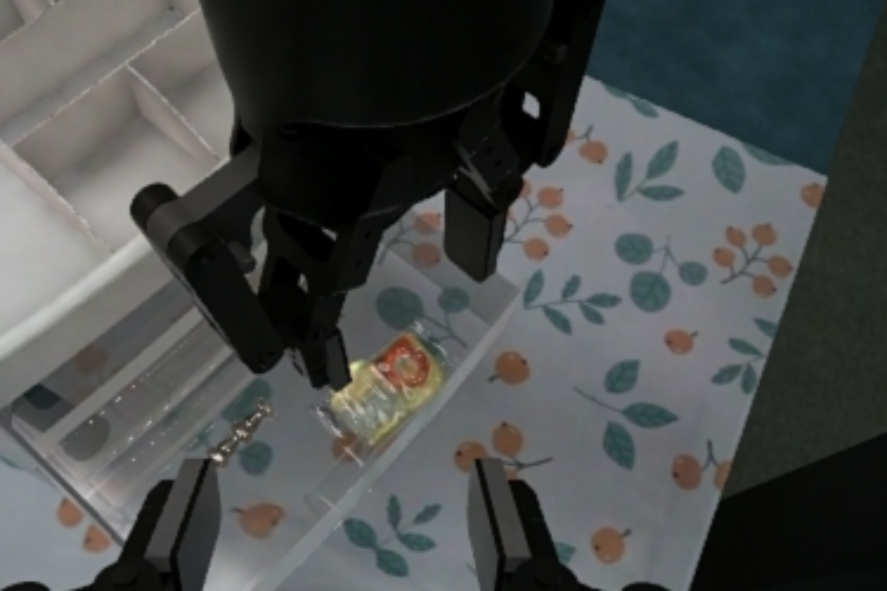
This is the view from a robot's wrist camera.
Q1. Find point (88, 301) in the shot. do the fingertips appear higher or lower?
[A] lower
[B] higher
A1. A

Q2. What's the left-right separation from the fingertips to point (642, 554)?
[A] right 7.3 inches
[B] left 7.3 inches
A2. A

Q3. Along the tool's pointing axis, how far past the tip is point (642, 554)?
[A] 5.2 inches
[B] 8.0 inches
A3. B

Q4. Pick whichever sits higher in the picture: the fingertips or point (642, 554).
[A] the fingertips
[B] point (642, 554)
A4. A

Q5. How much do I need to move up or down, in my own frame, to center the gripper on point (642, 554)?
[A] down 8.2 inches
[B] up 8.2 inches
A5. A

